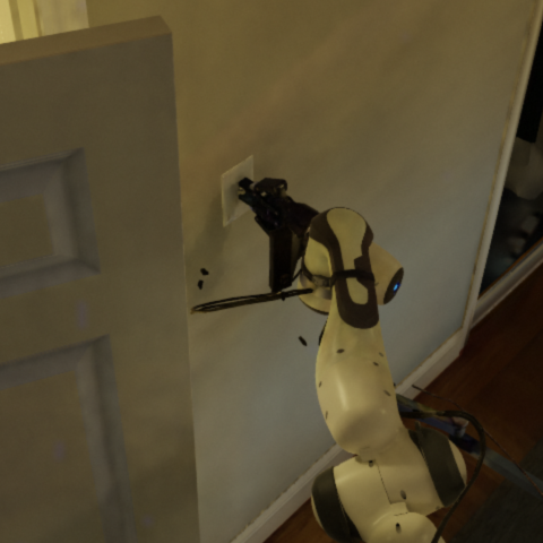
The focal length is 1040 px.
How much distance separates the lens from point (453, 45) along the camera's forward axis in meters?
2.270

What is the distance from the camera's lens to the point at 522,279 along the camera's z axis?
142.40 inches

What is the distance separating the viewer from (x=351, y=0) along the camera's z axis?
6.162 ft

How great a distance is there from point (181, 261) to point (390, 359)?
1799 millimetres

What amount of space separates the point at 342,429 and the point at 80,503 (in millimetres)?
400

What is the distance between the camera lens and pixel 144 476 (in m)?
1.524

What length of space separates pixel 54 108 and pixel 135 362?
16.53 inches

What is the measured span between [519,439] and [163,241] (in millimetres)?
2201

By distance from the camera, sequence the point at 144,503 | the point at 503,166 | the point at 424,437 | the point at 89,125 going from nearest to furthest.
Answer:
the point at 89,125 → the point at 424,437 → the point at 144,503 → the point at 503,166

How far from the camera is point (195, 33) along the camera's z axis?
5.257 feet

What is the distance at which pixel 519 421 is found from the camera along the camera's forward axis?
3.199m

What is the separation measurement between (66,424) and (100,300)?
0.225 metres

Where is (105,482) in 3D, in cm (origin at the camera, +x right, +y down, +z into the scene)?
(-23.7, 30.2, 151.0)

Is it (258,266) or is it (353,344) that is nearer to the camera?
(353,344)

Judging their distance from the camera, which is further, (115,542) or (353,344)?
(115,542)

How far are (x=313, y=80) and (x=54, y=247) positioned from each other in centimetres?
89.2

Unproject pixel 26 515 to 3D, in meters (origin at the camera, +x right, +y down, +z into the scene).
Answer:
(-0.343, 0.341, 1.481)

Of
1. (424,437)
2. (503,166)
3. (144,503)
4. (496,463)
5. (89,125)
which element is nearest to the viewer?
(89,125)

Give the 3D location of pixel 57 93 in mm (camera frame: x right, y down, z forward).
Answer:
(-208, -173, 1017)

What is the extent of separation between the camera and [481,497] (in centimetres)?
301.0

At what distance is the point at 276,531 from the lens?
292.9cm

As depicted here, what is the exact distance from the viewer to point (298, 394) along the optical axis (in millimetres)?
2599
